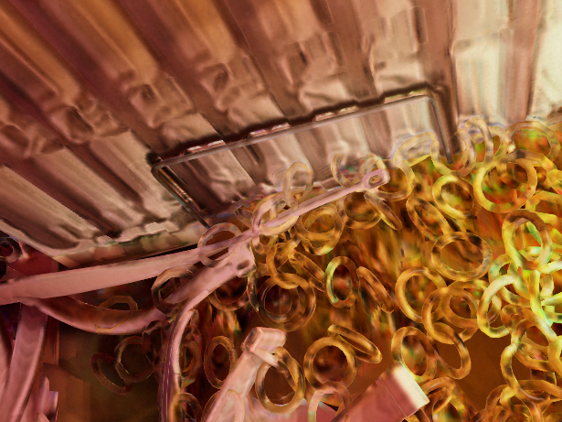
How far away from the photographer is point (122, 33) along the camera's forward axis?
0.224 m

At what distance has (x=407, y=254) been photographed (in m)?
0.294

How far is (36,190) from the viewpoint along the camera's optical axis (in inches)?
12.41

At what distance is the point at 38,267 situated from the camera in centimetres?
37.9

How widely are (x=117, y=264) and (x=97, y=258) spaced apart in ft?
0.176

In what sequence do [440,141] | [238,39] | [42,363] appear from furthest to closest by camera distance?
[42,363], [440,141], [238,39]

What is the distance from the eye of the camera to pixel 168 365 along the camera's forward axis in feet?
1.012

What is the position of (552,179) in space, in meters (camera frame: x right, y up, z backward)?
(0.120, 0.014, -0.256)

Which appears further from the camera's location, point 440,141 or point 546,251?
point 440,141

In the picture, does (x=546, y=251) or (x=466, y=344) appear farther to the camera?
(x=466, y=344)

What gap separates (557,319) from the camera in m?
0.249

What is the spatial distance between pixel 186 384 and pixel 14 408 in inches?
4.39

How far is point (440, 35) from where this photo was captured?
23.2cm

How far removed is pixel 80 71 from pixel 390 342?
0.182 meters

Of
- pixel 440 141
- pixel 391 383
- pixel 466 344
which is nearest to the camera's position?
pixel 391 383

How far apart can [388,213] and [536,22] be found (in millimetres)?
109

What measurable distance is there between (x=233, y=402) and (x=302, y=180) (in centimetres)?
12.4

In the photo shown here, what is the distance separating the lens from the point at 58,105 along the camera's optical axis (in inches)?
10.06

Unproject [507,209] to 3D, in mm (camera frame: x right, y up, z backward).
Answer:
(107, 1, -274)

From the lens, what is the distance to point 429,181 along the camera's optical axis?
0.310 meters

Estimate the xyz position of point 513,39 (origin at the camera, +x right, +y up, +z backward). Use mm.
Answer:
(95, 70, -237)

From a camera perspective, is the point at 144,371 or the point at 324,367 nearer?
the point at 324,367

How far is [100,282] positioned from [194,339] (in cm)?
6.4
